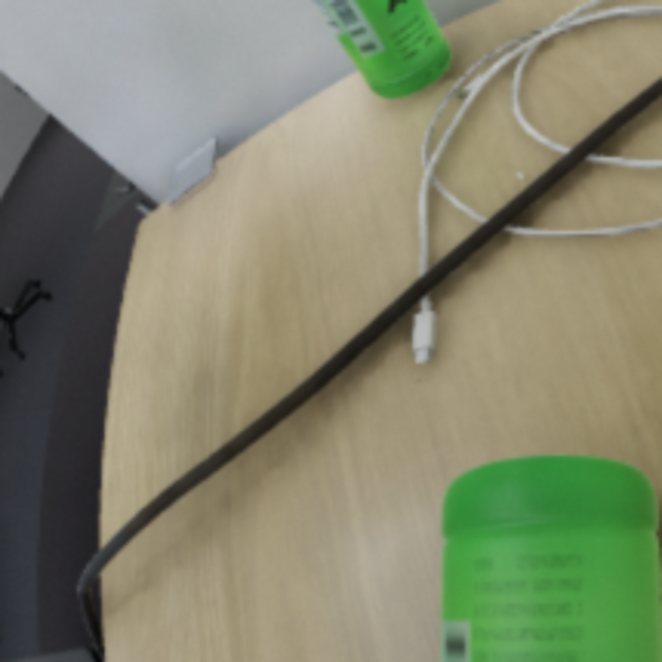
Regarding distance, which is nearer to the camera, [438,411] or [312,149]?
[438,411]

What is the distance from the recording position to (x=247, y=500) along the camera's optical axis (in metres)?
0.274

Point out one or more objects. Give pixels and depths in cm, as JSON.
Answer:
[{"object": "black cable", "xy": [281, 407], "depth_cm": 26.2}]

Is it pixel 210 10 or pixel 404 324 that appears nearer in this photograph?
pixel 404 324

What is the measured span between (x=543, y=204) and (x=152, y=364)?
11.19 inches

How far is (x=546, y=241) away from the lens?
0.242 meters

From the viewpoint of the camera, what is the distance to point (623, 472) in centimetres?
12.5

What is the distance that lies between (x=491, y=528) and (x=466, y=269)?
15.7 cm

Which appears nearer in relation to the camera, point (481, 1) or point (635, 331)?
point (635, 331)

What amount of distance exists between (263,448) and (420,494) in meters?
0.099

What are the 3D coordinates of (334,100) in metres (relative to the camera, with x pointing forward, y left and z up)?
(0.435, 0.006, 0.191)

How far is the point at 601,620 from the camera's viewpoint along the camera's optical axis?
0.104 metres

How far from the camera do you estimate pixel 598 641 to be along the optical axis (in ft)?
0.334

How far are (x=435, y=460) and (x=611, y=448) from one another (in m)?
0.073

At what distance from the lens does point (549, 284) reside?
22.9cm

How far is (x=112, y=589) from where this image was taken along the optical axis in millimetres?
313

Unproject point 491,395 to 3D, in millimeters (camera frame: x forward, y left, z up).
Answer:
(220, -66, -27)

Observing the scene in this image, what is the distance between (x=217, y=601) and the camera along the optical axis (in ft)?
0.839
